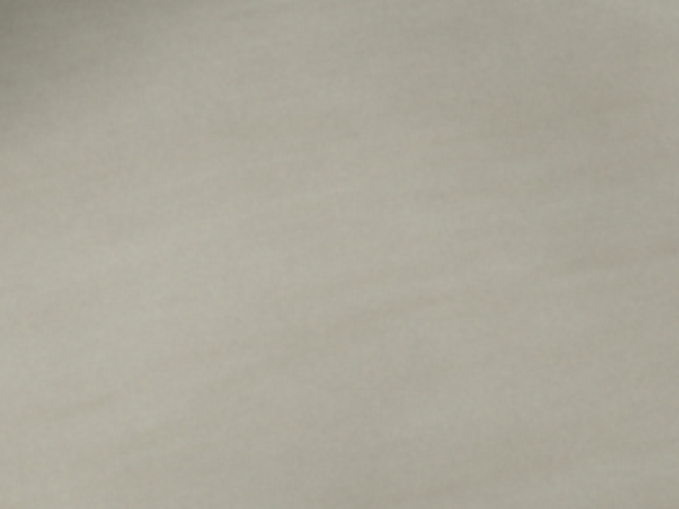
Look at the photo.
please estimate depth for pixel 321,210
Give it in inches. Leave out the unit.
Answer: 8.5
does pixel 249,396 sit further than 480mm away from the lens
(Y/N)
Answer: N
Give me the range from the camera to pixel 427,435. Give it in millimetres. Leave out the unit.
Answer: 197
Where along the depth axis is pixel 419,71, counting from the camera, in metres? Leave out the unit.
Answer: 0.239
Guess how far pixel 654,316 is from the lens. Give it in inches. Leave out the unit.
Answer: 8.6
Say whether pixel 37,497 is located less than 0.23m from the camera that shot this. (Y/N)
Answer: Y
